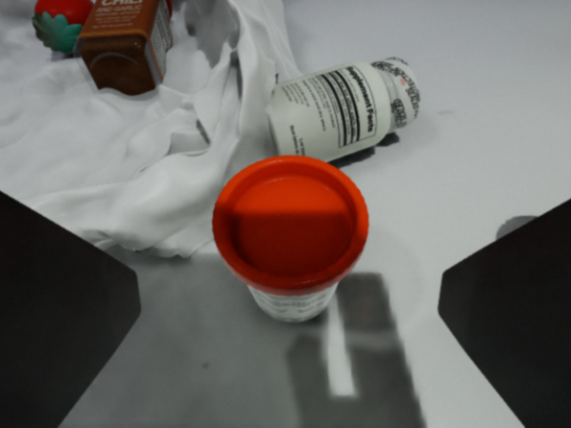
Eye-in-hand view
### How far from the tips of my gripper is the spot at pixel 25,57 (centimetres)? Answer in JSON.
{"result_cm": 30.7}

### how far to strafe and how far to raise or lower to aim at the white plastic bottle at 350,99
Measure in centimetres. Answer in JSON. Positive means left and up.
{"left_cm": -3.0, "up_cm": 4.5}

### Please say distance from gripper finger tip until the spot at pixel 374,129. Measure in centimetres. Answer in JSON.
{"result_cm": 11.5}

### how far from the spice jar at 111,33 are the gripper tips right now
Measure in centimetres. Answer in JSON.
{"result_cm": 19.9}

### How big a vertical shift, in the gripper's own frame, aims the gripper at the spot at pixel 212,70 (centimetres)? Answer in JSON. Use signs: + is up.
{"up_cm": 6.0}

### The spot at pixel 212,70 right of the gripper? Answer in JSON.
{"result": false}

